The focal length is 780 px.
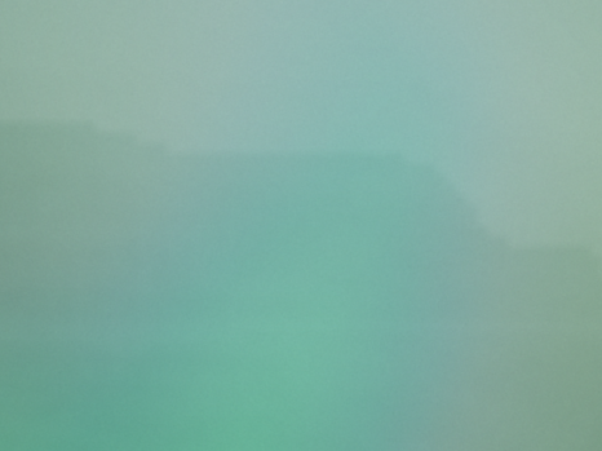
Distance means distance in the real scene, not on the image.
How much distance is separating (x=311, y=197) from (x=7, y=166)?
0.078 ft

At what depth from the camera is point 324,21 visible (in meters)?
0.058

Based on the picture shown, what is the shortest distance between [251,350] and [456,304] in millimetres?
15

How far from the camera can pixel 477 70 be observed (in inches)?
2.22

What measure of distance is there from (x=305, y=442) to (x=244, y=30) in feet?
0.100

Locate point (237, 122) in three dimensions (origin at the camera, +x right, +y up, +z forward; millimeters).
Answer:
(-5, 8, 58)

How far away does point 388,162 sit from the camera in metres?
0.056

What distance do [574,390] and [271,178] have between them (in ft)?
0.084

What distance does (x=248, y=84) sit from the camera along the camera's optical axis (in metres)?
0.058

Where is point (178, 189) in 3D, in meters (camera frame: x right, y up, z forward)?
(-0.009, 0.003, 0.058)

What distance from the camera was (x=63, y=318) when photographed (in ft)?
0.189

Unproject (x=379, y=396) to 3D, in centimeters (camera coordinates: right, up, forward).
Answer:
(0.5, -1.2, 5.5)

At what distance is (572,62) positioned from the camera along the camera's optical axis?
0.183 ft

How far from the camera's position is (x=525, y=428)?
5.4 centimetres

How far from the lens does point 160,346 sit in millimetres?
57

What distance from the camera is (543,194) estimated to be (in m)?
0.055
